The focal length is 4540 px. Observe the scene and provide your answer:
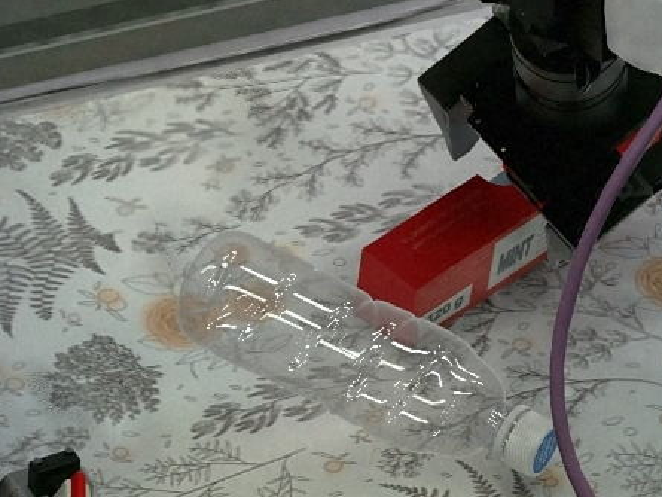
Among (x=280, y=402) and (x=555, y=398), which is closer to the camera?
(x=555, y=398)

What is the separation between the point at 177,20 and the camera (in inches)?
40.12

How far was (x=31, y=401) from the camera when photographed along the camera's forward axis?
2322mm

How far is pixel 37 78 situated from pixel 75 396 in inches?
51.88

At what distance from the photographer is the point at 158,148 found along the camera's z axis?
97.14 inches

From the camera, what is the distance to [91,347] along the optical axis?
7.718 feet

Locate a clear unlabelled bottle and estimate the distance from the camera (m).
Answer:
[403, 377], 2.265 m

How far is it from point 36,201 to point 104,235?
45mm

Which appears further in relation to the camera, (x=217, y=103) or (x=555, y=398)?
(x=217, y=103)

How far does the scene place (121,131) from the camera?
8.122ft

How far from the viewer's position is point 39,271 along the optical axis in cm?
239.2

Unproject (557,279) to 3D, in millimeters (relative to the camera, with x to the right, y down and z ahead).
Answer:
(120, 16, 2407)

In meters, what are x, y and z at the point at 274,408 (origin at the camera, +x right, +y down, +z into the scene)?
(-0.029, 0.082, 2.326)

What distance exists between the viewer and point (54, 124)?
247.8 centimetres

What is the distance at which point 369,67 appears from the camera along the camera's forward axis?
2.525 meters

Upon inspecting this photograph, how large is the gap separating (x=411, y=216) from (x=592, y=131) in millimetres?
175

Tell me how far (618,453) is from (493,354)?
92 millimetres

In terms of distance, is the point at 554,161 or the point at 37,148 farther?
the point at 37,148
